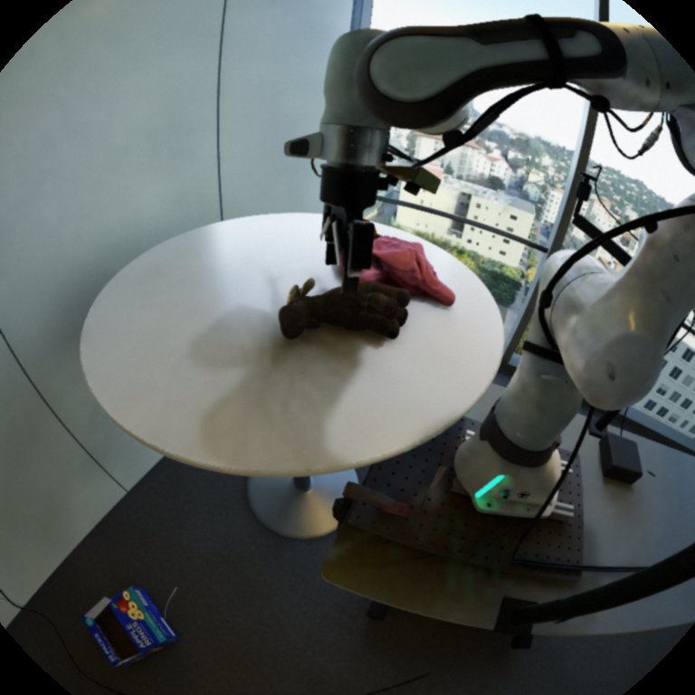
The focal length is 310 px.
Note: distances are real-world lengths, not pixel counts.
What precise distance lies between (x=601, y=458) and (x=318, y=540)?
1.122m

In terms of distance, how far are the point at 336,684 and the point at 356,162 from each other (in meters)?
1.525

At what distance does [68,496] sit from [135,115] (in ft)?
4.854

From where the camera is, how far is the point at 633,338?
174 mm

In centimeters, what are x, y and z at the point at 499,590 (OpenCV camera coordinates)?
(24.7, 39.4, 34.1)

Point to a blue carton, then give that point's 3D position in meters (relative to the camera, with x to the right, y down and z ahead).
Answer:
[132,614], at (-0.824, 1.022, 0.635)

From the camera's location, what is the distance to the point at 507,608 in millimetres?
306

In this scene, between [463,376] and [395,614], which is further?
[395,614]

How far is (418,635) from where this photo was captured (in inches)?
32.27

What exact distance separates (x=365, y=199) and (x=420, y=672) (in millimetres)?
1524

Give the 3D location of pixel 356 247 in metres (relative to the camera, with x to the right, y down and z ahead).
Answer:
(0.010, -0.117, 0.344)

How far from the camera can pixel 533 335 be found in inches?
13.65

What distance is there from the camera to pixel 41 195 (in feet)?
1.529

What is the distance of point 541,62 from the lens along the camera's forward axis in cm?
12.7

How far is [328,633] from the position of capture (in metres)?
0.825

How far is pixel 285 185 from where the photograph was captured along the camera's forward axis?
4.740 feet

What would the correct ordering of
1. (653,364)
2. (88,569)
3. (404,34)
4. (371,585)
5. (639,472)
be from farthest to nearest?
(88,569)
(639,472)
(371,585)
(653,364)
(404,34)

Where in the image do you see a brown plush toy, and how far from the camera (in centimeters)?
(383, 302), 43.4 centimeters

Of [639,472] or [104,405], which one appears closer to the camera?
[104,405]
